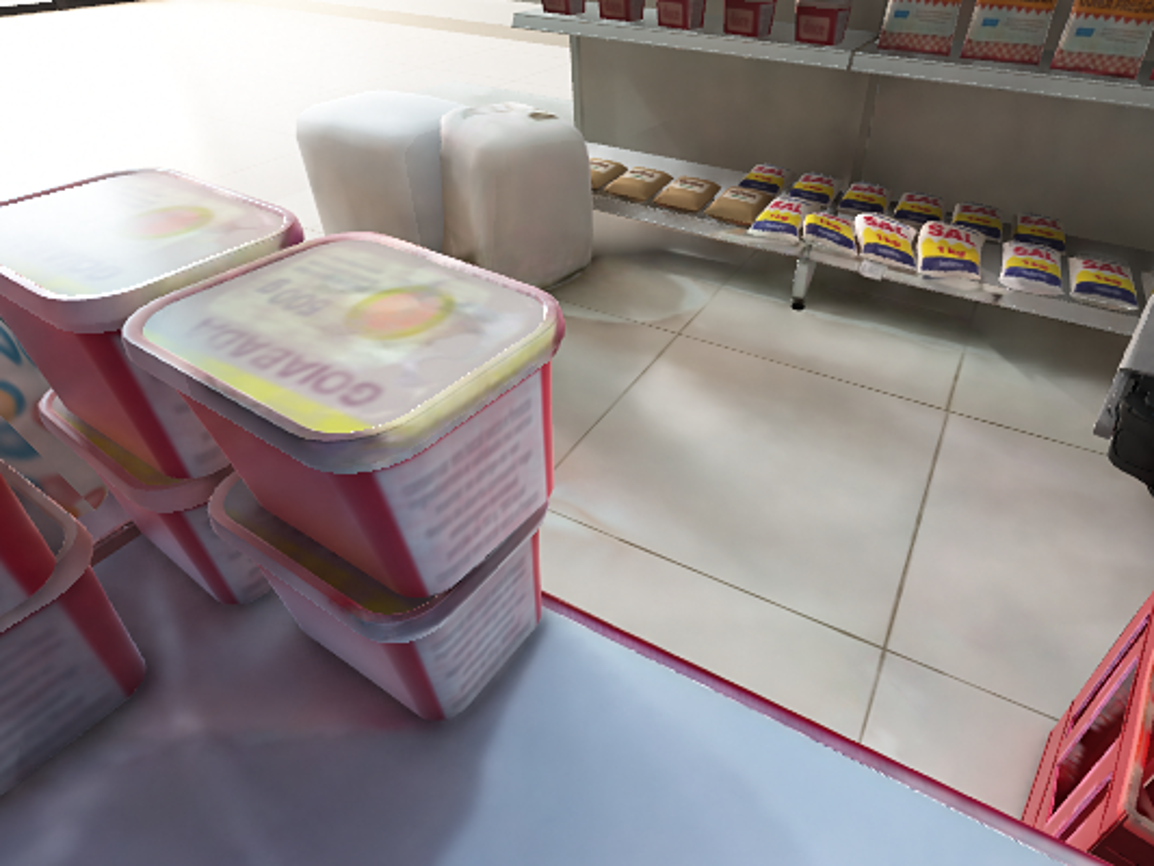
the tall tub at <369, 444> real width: 125mm
